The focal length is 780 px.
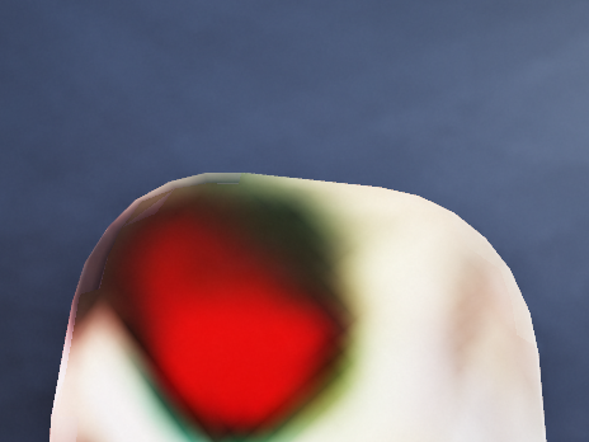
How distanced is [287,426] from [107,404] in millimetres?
17

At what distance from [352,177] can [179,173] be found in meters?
0.03

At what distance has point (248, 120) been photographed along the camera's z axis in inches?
5.98

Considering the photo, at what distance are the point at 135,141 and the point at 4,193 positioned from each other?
0.03 metres

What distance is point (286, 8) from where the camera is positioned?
0.16 metres

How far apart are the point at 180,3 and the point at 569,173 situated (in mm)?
85

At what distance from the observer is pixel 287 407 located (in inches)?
2.82

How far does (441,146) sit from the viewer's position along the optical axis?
0.15 meters

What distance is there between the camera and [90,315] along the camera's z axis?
0.08 meters

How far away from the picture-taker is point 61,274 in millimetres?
143

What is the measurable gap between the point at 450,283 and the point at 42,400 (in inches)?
3.38

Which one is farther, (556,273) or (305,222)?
(556,273)

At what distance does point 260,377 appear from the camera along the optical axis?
0.07 m

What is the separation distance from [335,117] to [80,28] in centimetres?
5.5

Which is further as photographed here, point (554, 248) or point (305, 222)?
point (554, 248)

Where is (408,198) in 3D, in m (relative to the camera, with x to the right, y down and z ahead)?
(0.013, -0.003, 0.086)

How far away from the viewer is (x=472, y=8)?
16.0 cm

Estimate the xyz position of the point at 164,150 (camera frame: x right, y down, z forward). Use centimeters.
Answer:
(-2.5, -1.4, 15.0)

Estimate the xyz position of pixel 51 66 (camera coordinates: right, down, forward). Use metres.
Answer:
(-0.048, -0.031, 0.155)

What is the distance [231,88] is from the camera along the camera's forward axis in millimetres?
154
